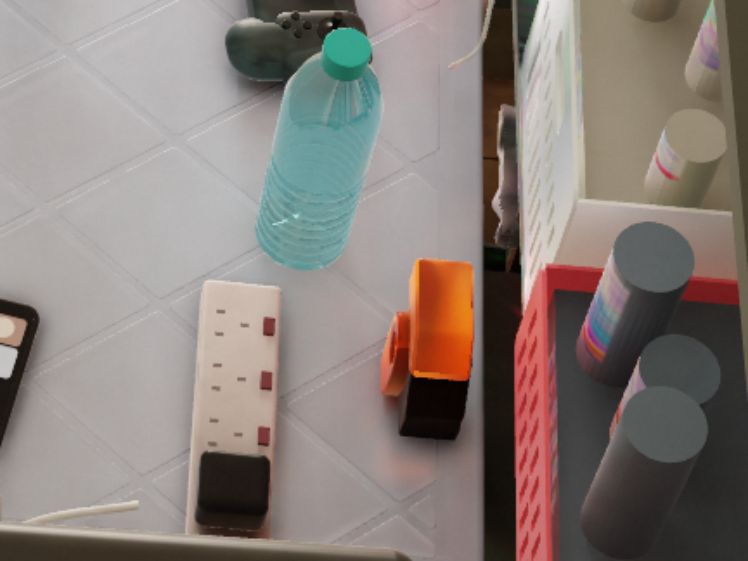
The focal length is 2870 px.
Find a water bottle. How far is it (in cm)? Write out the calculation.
Pixel: (305, 170)
Opposite edges: (273, 136), (370, 160)
Size in the image = sqrt((370 - 273)^2 + (160 - 136)^2) = 100 px
True size ≈ 6.7 cm
Distance = focal length * true size / size in the image = 2870 * 6.7 / 100 = 192.3 cm
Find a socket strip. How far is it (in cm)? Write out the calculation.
Pixel: (238, 354)
Opposite edges: (194, 407), (274, 412)
Size in the image = sqrt((274 - 194)^2 + (412 - 407)^2) = 80 px
True size ≈ 5.5 cm
Distance = focal length * true size / size in the image = 2870 * 5.5 / 80 = 197.3 cm
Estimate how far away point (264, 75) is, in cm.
210.9
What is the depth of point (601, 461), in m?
1.716
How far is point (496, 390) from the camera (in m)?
2.546
